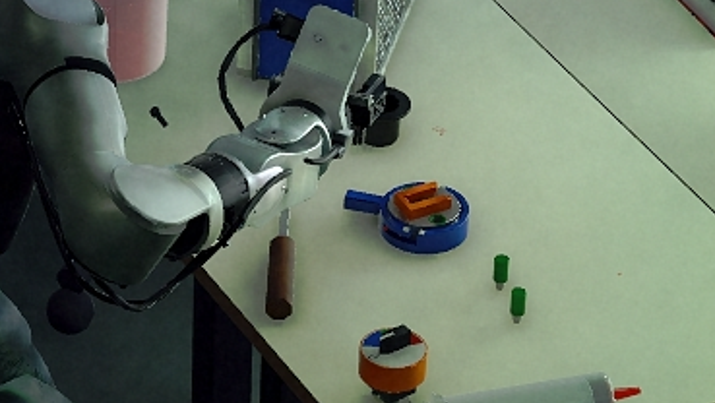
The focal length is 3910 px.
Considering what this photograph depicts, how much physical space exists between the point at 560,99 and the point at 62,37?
2.041 ft

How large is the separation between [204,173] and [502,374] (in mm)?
336

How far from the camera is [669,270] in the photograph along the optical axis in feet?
9.92

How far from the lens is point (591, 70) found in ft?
10.67

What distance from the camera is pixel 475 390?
289.2 cm

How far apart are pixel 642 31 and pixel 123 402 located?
1.02 m

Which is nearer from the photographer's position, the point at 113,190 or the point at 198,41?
the point at 113,190

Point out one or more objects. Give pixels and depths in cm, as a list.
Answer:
- grey disc (419, 202): 303.0 cm
- round orange dial (386, 367): 282.9 cm
- blue collar (371, 204): 305.0 cm

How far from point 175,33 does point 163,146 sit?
0.17m

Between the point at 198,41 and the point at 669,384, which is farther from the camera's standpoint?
the point at 198,41

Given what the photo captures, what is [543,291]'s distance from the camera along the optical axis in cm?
299.6

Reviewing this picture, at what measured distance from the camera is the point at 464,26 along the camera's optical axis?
3301 mm

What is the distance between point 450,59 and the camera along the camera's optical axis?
3.26 metres

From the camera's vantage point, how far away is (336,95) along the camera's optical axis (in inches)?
111.92

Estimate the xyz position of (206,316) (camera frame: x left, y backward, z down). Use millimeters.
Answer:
(152, -3926, 116)

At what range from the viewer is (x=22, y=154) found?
2.88 metres

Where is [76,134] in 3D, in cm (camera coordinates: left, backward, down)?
(19.2, -266.2, -4.6)

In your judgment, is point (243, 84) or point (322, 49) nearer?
point (322, 49)
